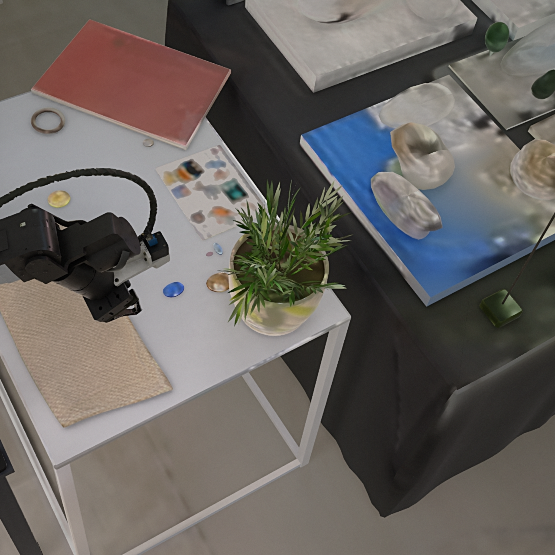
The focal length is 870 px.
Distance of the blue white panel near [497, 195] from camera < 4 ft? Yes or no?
No.
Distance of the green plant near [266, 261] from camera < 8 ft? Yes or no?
Yes.
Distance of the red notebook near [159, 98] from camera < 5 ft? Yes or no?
No.
